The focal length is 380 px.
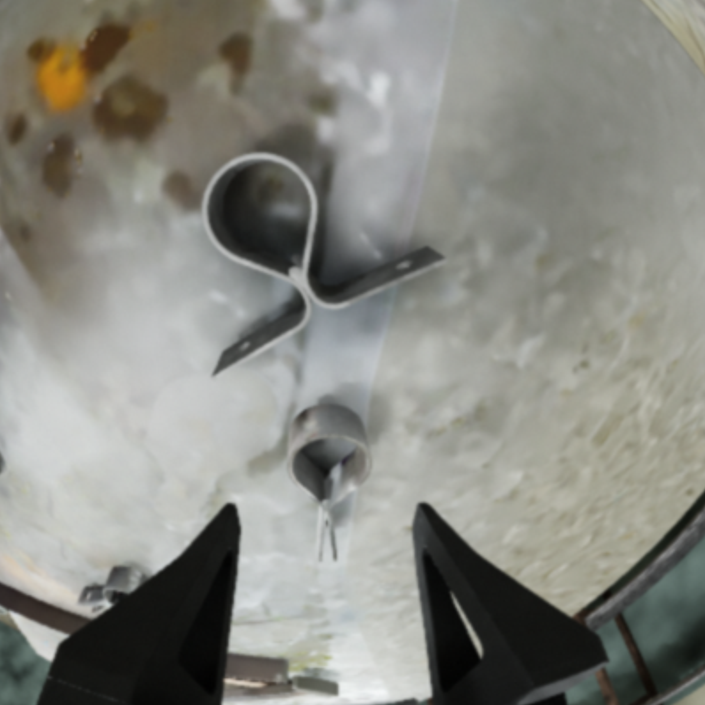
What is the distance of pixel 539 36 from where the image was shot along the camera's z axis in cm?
10.9

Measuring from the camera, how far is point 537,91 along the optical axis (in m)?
0.121

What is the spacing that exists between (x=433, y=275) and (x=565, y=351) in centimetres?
8.7

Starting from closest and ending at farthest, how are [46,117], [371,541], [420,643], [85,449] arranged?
[46,117] < [85,449] < [371,541] < [420,643]

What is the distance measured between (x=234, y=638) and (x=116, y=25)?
1.528 ft

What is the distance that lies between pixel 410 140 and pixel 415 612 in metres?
0.351

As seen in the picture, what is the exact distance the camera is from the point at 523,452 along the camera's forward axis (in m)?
0.205

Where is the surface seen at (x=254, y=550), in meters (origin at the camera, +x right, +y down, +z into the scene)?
(-0.063, 0.130, 0.221)

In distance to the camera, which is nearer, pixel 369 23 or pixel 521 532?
pixel 369 23

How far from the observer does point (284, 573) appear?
9.30 inches

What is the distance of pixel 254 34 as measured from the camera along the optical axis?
0.103 m

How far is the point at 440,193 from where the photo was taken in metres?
0.138

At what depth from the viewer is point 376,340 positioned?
0.536 ft

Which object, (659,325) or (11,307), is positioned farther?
(659,325)

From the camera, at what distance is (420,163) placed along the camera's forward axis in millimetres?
132

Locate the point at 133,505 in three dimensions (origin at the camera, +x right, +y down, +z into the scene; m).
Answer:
(-0.135, 0.096, 0.196)

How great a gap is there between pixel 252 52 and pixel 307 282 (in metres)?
0.092
